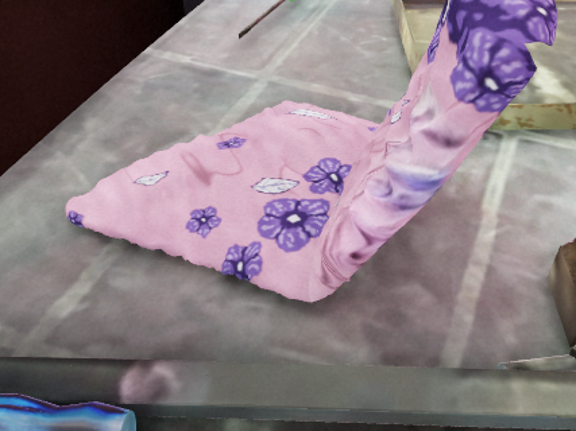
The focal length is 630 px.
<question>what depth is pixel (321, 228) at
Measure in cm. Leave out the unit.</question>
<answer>25.0</answer>
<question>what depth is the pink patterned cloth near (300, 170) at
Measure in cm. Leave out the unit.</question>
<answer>27.8</answer>
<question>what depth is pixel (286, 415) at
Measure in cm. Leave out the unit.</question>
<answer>19.9</answer>
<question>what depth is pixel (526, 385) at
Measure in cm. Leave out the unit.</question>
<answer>19.7</answer>
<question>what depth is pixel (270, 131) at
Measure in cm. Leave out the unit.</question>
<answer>30.3</answer>
